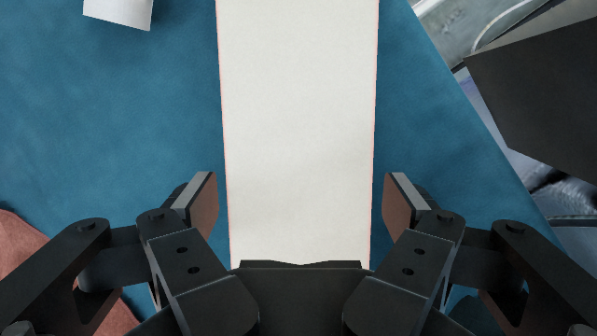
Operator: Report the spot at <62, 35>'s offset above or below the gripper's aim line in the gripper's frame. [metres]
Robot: You'd move 0.064 metres up.
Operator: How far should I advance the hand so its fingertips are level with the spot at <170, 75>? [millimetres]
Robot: Roughly 72 millimetres ahead of the tips.
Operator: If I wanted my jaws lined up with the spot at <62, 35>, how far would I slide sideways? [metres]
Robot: 0.147 metres left, more or less.
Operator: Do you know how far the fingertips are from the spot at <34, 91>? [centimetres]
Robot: 19.7 centimetres.
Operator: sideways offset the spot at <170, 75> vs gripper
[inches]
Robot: Close to 3.0 inches left.
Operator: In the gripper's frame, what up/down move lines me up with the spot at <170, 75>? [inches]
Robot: It's 1.7 inches up in the gripper's frame.
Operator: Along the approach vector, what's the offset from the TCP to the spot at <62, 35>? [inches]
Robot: Around 3.5 inches forward.
